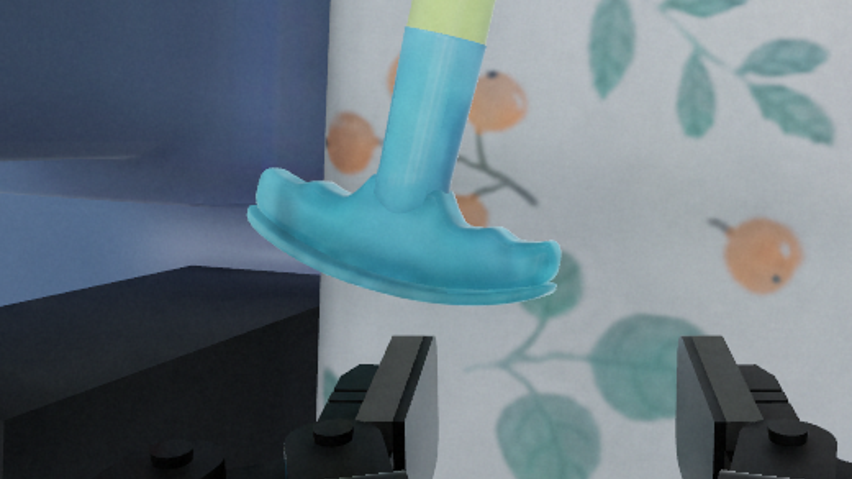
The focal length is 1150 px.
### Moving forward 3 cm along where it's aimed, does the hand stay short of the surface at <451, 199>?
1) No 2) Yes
2) Yes

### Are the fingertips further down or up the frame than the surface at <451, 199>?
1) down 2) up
1) down

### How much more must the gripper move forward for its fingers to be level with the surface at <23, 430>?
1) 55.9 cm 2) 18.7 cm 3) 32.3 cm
2) 18.7 cm

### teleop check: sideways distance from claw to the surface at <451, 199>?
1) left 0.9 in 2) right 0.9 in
1) left 0.9 in

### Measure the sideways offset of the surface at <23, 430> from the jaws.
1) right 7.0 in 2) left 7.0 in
2) left 7.0 in

